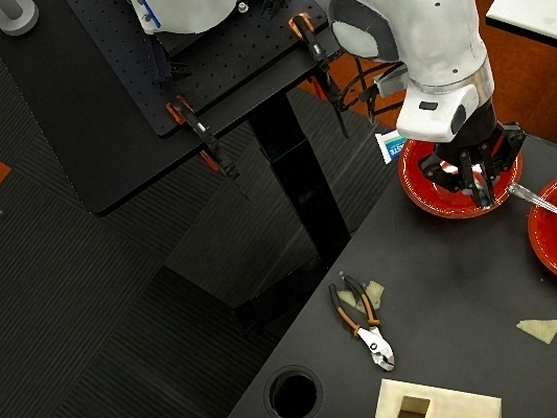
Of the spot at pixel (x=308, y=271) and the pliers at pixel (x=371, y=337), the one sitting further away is the spot at pixel (x=308, y=271).
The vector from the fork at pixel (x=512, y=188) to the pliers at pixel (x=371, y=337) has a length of 0.29 m.
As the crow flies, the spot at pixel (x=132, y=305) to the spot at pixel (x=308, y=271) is 0.49 m.
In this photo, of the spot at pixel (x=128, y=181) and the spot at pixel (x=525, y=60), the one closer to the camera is the spot at pixel (x=128, y=181).
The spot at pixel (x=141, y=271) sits 2.22 m from the camera.
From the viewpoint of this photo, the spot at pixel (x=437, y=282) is 1.23 m away.
